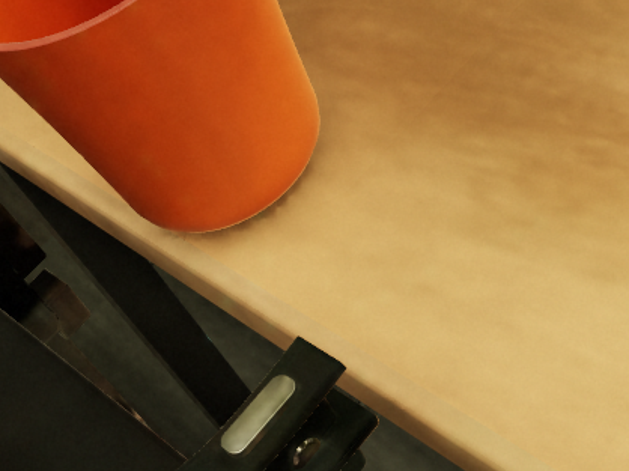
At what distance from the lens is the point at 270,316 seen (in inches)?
11.79

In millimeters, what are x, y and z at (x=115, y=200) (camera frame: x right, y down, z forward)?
(-58, -10, 351)

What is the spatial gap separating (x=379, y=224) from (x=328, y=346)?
3.6cm

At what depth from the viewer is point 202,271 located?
318mm

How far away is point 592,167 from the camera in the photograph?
289 mm

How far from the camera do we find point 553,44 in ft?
1.051

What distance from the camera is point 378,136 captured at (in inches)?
12.77

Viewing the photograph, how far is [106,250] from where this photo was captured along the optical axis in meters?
0.896

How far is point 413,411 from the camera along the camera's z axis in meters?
0.267

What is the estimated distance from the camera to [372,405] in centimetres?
28.8

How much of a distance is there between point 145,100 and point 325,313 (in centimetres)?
6.7

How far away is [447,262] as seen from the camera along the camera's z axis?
0.288 m

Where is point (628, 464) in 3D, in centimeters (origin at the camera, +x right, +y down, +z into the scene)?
(6.0, 4.3, 23.9)

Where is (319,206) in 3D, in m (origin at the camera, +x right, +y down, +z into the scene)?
(0.001, -0.008, 0.316)

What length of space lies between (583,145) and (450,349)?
0.205 feet
